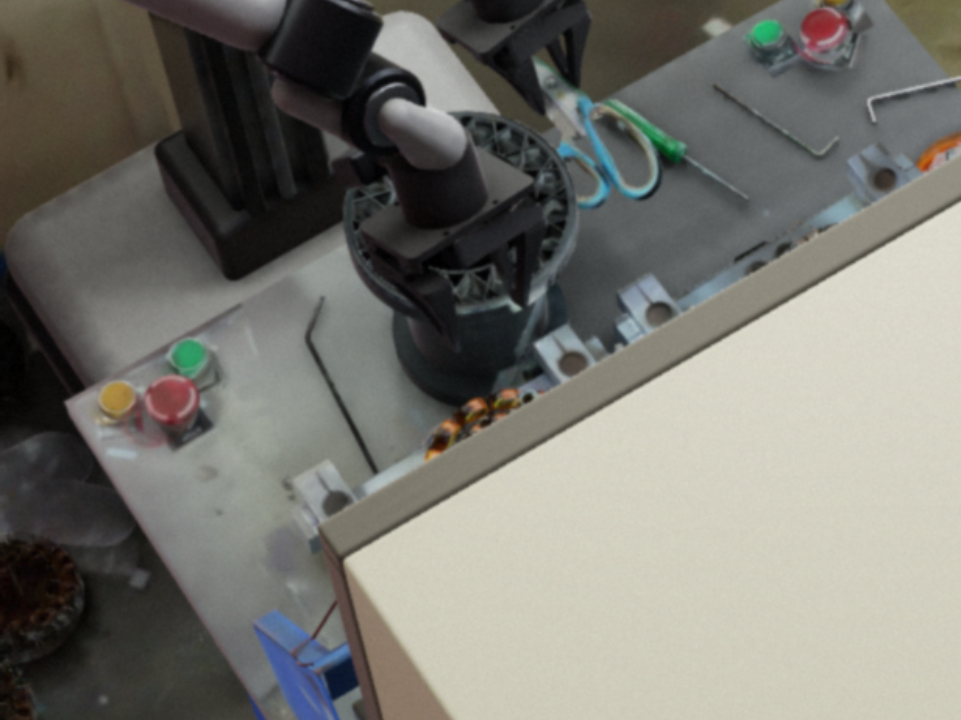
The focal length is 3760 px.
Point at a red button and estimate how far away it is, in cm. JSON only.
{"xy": [173, 391], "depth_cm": 271.1}
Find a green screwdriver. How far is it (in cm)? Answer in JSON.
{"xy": [662, 142], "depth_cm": 280.8}
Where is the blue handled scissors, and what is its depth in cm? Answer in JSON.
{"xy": [556, 95], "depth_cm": 275.8}
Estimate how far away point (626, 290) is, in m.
2.700
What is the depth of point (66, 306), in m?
3.505
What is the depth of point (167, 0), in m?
2.273
